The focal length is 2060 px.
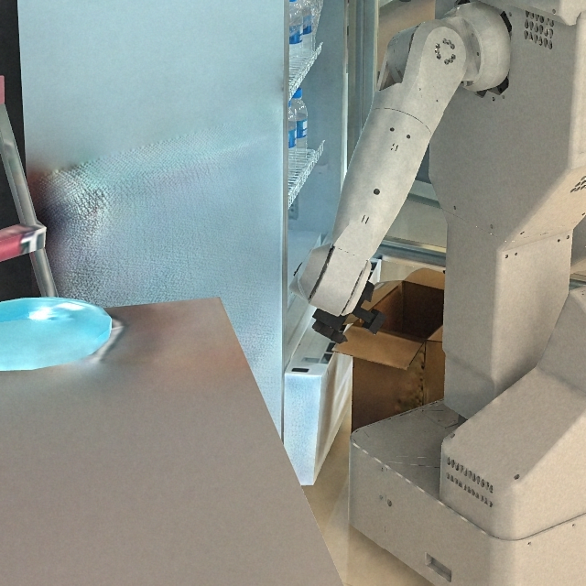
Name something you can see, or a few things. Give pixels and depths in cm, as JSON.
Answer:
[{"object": "cyan dish", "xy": [70, 334], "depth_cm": 322.2}]

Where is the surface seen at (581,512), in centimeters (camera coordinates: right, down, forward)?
(53.2, 40.4, 379.3)

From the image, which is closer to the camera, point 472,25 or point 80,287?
point 472,25

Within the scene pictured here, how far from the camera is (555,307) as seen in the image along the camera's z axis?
12.773 ft

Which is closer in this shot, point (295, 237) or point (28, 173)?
point (28, 173)

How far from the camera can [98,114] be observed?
392.0 centimetres

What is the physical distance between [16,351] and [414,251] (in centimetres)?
150.2

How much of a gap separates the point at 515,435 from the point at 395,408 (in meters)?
0.53

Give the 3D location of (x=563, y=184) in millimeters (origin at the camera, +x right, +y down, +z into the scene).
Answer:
(471, -189, 3582)

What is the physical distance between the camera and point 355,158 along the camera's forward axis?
3.48 metres

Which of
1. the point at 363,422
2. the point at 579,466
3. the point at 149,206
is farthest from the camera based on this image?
the point at 363,422

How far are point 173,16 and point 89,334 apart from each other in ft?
2.68

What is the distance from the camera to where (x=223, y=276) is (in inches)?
157.86

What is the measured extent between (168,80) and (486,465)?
0.93 m

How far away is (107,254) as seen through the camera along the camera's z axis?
159.22 inches

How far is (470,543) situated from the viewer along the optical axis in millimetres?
3780

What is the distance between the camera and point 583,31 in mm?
3429

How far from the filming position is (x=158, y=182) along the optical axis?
395.4 centimetres
